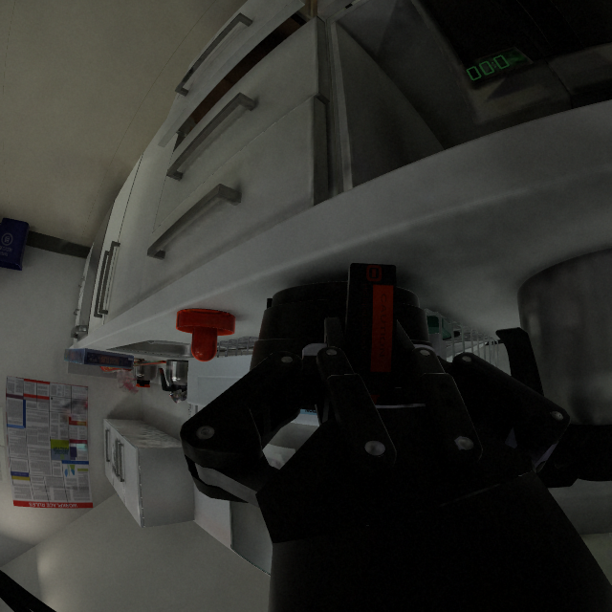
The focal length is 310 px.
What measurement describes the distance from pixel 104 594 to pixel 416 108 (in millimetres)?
2273

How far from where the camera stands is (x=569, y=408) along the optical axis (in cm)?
16.2

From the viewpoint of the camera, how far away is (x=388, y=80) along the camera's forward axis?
0.416 meters

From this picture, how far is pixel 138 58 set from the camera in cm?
68.9

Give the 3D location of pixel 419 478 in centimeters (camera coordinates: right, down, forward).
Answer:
(2.9, 4.4, 6.9)

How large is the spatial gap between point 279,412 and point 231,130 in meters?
0.422

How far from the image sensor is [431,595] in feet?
0.085

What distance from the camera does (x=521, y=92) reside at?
14.9 centimetres

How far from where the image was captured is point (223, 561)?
1087mm

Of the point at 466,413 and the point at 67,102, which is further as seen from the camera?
the point at 67,102

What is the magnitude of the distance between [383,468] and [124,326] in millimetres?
588

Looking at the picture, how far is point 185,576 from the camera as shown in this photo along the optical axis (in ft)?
3.335

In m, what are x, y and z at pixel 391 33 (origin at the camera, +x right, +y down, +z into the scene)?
(0.130, -0.412, 0.337)

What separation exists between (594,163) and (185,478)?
186.9cm

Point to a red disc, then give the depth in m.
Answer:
(193, 317), 0.338 m

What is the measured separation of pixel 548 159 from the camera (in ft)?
0.334

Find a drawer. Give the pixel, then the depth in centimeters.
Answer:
(277, 76), 34.6 centimeters

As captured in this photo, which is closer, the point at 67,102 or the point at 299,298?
the point at 299,298
